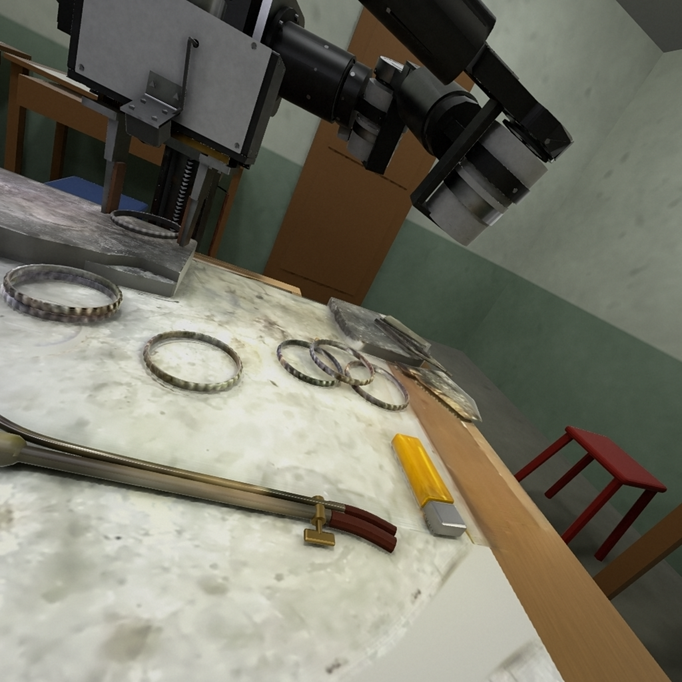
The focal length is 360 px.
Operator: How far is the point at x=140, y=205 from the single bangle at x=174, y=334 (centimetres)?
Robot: 163.8
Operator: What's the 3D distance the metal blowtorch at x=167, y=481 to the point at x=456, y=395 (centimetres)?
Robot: 30.4
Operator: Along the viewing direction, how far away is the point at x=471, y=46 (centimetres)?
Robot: 31.4
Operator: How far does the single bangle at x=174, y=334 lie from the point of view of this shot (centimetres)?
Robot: 25.7
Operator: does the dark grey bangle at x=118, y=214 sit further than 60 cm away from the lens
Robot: Nope
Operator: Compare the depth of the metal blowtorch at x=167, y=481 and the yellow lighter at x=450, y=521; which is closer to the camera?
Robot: metal blowtorch
